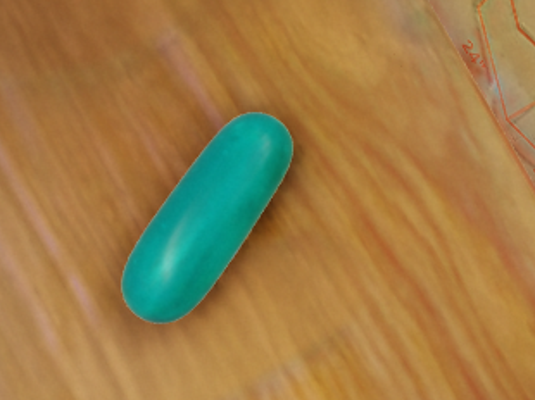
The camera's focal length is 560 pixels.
Actual length of the teal toy cucumber, please.
(1) 1.8 centimetres
(2) 3.5 centimetres
(3) 0.9 centimetres
(4) 6.9 centimetres
=> 4
Depth to the teal toy cucumber, please.
(1) 52.1 centimetres
(2) 15.2 centimetres
(3) 34.5 centimetres
(4) 22.9 centimetres
=> 2
How wide is the teal toy cucumber, so I know how far to open the claw?
(1) 2.5 centimetres
(2) 0.7 centimetres
(3) 1.3 centimetres
=> 1
